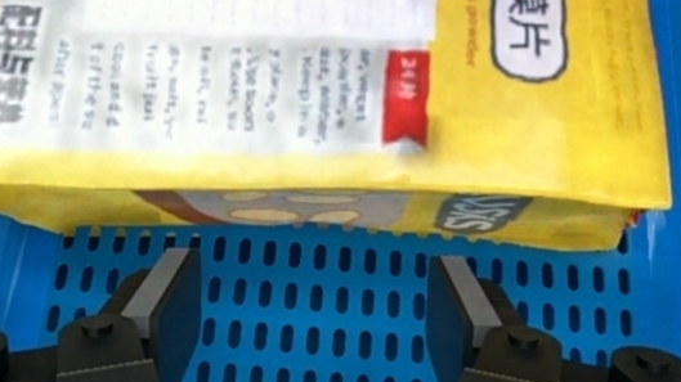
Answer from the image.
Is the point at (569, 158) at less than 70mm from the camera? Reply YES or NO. NO
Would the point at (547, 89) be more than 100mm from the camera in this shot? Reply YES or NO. YES
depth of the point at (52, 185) about 145mm
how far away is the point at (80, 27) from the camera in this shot about 153mm
